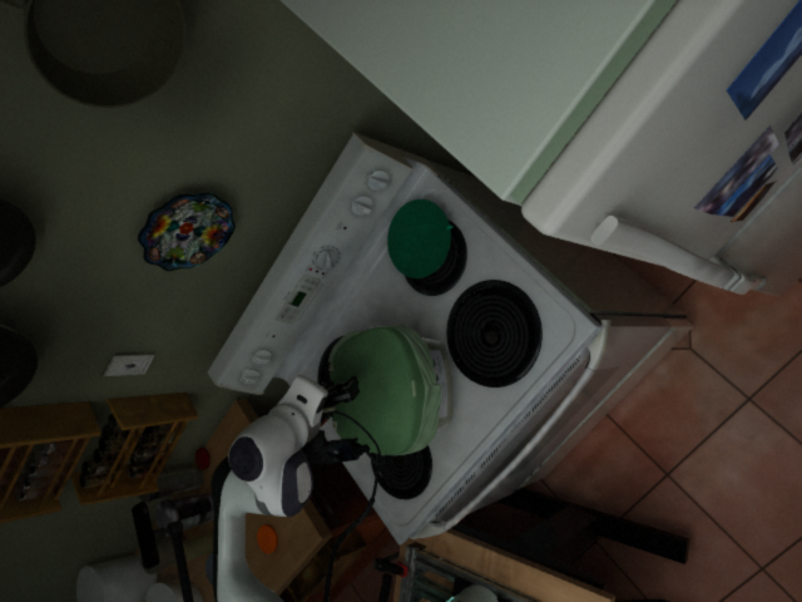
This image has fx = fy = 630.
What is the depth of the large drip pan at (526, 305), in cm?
143.5
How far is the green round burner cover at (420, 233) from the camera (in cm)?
156.3
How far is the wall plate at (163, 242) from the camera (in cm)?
134.1
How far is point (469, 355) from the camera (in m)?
1.499
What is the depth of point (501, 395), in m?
1.434
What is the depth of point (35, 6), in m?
0.888
